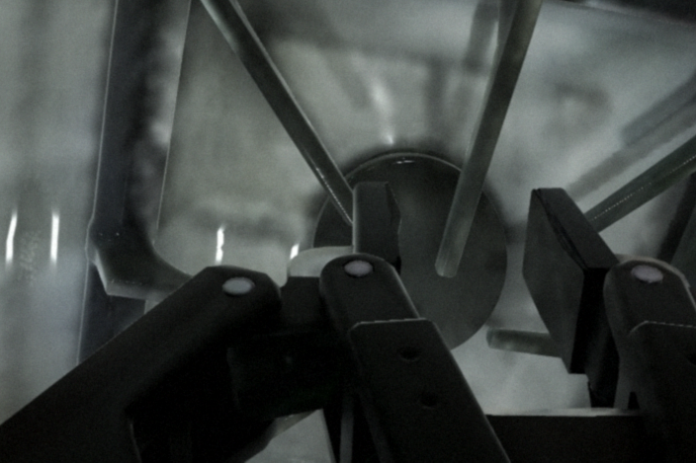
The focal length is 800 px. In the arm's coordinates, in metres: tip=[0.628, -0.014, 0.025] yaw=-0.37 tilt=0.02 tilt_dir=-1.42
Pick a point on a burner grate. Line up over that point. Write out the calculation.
Burner grate: at (134, 269)
Where the gripper would land: (406, 77)
Offset right in the picture: about -0.089 m
Offset up in the picture: about -0.055 m
Picture right, in the arm's axes = (cos(yaw), sin(yaw)) = (cos(-0.37), sin(-0.37)) = (0.932, -0.362)
Picture up, in the arm's axes = (-sin(yaw), cos(yaw)) = (0.362, 0.932)
Move = offset right * picture right + offset up * picture up = -0.089 * (0.932, -0.362) + (-0.055) * (0.362, 0.932) = (-0.103, -0.019) m
Goal = tip + move = (0.628, -0.014) + (-0.103, -0.019) = (0.525, -0.033) m
Distance to move = sqrt((-0.103)^2 + (-0.019)^2) = 0.105 m
Lined up before the move (within 0.02 m)? 0.105 >= 0.02, so no
